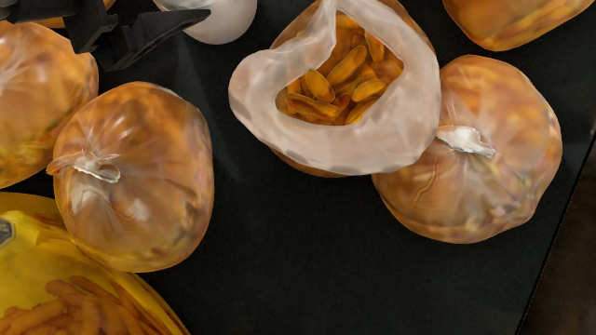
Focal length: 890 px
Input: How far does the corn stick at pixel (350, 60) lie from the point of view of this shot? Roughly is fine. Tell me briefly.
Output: 29 inches, roughly.
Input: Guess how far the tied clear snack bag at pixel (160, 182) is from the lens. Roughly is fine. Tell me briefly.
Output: 29 inches from the camera.
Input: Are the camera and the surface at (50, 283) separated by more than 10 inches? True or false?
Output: True
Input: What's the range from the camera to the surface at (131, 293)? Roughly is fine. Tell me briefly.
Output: Its depth is about 31 inches.
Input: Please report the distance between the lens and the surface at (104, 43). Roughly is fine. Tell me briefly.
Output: The depth is 26 inches.
